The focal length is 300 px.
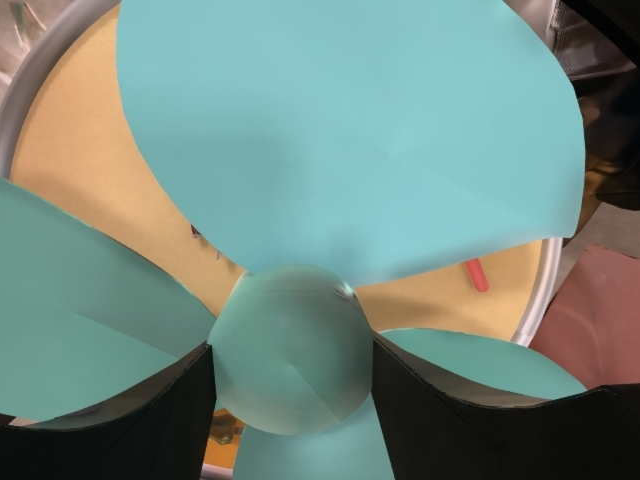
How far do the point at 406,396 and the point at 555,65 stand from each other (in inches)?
5.80

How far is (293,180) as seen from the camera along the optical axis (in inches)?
5.12

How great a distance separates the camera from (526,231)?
159 mm

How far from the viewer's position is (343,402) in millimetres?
132

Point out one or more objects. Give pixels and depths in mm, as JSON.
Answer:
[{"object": "red screwdriver", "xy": [471, 267], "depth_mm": 210}]

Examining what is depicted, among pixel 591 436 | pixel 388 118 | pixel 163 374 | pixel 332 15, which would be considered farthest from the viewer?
pixel 388 118

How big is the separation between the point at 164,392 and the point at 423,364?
3.02 inches

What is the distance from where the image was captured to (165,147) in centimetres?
11.1

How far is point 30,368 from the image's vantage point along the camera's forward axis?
147mm

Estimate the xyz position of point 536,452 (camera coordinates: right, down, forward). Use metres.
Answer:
(0.033, 0.032, 0.048)

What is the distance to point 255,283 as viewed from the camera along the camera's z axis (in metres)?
0.125

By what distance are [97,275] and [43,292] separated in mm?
26

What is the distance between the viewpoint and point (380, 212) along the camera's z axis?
0.144 m

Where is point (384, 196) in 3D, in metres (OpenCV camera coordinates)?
(0.030, -0.020, 0.142)

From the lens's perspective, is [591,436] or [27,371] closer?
[591,436]

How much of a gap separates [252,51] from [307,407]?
145 millimetres

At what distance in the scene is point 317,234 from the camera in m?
0.141

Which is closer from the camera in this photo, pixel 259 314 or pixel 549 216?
pixel 259 314
